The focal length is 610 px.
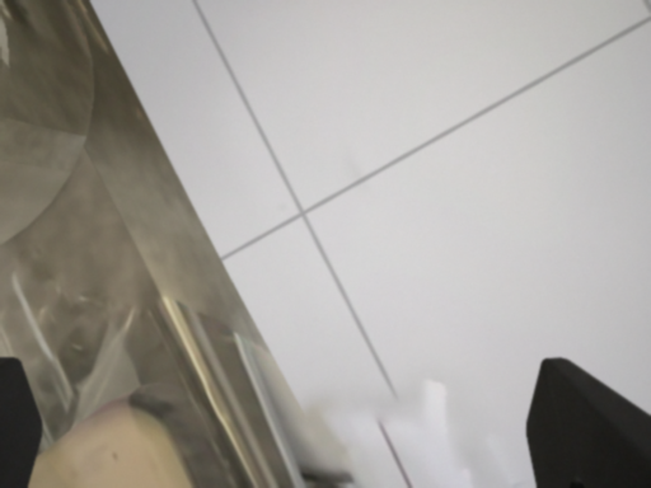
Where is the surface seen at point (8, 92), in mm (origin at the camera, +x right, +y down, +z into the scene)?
(-248, -119, 480)

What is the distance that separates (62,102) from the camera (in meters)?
0.532

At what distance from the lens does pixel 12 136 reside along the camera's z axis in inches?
19.54

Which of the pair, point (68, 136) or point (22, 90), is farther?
point (68, 136)

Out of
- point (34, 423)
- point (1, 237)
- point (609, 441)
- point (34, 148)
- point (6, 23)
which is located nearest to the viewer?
point (609, 441)

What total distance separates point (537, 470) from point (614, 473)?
23 millimetres

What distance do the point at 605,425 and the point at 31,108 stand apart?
20.97 inches

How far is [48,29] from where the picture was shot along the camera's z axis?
0.526 metres

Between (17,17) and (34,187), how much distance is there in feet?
0.471

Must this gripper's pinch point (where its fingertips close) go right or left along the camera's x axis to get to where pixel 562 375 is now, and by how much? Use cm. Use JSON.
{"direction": "right", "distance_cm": 3.4}

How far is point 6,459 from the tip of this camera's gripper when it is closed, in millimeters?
35

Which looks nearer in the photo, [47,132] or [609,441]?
[609,441]

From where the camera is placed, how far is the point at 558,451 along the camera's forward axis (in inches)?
2.93

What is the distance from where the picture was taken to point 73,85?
1.775 ft

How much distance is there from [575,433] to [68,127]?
0.553 meters

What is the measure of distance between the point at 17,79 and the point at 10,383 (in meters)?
0.478

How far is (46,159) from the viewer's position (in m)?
0.538

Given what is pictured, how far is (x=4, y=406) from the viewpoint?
3.00 inches

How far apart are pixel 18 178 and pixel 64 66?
10.5 centimetres

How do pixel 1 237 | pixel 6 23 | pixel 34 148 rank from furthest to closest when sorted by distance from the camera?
pixel 1 237, pixel 34 148, pixel 6 23

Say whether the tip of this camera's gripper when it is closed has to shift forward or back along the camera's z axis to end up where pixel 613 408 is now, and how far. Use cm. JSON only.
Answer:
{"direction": "back", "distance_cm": 1.9}

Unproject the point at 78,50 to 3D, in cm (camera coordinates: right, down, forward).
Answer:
(-22.3, -17.5, 55.3)

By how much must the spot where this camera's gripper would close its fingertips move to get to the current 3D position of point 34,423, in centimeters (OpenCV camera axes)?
(-3.4, 0.5, 0.0)

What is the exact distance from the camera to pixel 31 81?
497mm

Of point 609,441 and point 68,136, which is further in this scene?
point 68,136

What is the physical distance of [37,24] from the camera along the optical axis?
0.514 m

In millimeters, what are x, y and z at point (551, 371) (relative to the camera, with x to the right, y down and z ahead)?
(28, 16, 77)
